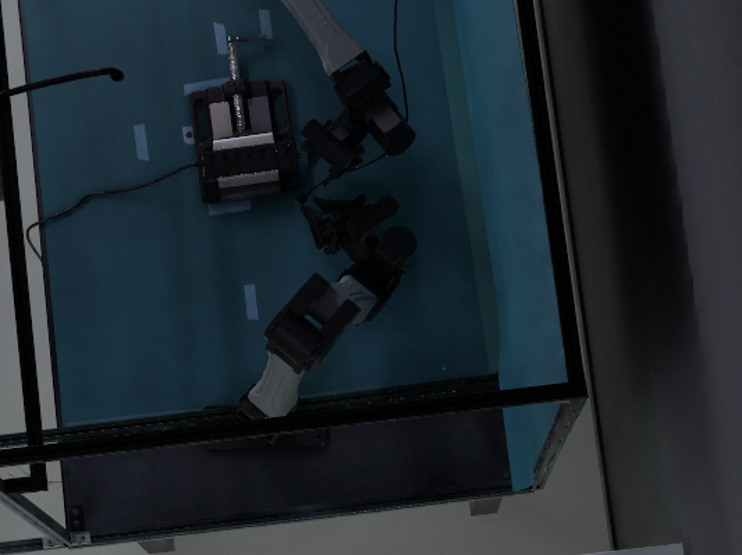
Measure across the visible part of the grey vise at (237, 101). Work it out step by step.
True size ≈ 19.2 cm
Endpoints: (229, 37), (244, 147)
Size in pixels = √((244 − 229)² + (147 − 37)²) = 111 px
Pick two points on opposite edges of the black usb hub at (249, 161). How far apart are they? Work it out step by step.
True size ≈ 16.9 cm
Endpoints: (199, 168), (300, 154)
Size in pixels = √((300 − 199)² + (168 − 154)²) = 102 px
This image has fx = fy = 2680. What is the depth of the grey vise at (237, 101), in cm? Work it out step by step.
Distance from the camera = focal length × true size ÷ size in pixels = 2680 × 19.2 ÷ 111 = 463.6 cm
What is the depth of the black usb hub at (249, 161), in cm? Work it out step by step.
Distance from the camera = focal length × true size ÷ size in pixels = 2680 × 16.9 ÷ 102 = 444.0 cm
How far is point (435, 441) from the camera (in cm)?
437.0
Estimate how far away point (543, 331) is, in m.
3.70
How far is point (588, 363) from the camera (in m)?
5.05
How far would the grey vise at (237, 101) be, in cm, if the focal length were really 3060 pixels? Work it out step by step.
Distance from the camera = focal length × true size ÷ size in pixels = 3060 × 19.2 ÷ 111 = 529.3 cm
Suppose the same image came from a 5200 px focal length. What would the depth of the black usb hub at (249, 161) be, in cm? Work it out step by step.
Distance from the camera = focal length × true size ÷ size in pixels = 5200 × 16.9 ÷ 102 = 861.6 cm
